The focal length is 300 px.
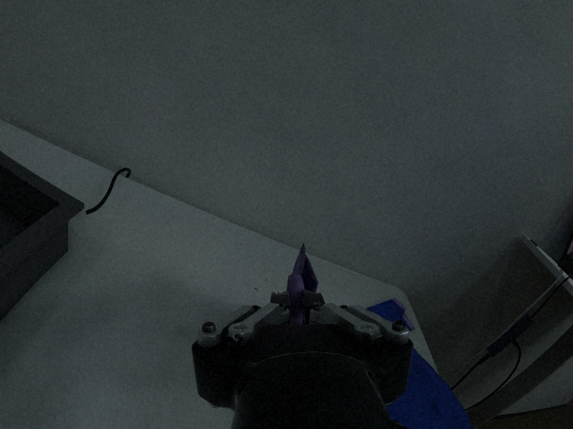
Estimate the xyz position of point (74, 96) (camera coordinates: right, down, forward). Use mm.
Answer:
(-412, -231, 442)

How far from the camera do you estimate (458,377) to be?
0.93 m

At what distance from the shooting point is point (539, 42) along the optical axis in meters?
0.37

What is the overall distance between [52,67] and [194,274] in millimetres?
505

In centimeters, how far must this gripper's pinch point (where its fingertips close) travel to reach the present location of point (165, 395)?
17.8

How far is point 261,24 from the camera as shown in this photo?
0.40m

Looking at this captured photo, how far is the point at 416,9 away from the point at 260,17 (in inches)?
10.28

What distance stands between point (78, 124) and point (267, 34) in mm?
403

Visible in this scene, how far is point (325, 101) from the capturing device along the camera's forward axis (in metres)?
0.46

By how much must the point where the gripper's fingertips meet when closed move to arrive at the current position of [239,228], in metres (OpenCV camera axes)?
(-0.096, -0.036, 0.333)

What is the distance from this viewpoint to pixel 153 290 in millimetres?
347

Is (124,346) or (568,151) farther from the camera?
(568,151)

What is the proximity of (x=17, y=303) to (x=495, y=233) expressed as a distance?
2.894 ft

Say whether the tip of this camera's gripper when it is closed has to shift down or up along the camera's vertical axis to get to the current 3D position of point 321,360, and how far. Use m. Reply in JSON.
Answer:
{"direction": "up", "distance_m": 0.020}

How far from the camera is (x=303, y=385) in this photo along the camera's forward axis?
0.07 metres

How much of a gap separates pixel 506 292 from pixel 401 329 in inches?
33.99

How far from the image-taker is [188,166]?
51.9cm

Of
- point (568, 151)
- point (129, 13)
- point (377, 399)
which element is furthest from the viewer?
point (568, 151)

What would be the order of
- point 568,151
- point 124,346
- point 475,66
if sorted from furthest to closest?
1. point 568,151
2. point 475,66
3. point 124,346

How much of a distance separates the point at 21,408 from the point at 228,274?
341mm

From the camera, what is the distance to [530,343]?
0.86 m

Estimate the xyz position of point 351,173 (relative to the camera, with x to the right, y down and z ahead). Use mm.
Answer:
(118, -74, 526)

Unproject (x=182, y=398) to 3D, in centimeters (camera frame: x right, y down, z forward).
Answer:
(-10.7, 18.8, 25.1)

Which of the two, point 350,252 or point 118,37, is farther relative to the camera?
point 350,252

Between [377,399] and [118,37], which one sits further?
[118,37]

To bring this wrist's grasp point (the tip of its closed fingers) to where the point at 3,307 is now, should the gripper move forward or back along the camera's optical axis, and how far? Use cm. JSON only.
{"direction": "back", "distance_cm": 3.3}

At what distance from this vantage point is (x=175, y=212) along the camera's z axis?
1.659 ft
